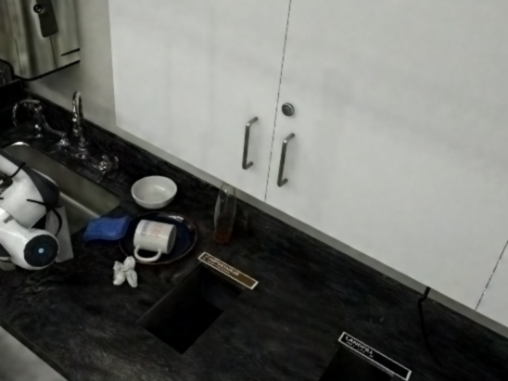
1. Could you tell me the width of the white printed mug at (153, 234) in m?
0.11 meters
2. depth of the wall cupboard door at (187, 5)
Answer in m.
0.91 meters
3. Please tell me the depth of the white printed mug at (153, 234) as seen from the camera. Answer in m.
1.40 meters
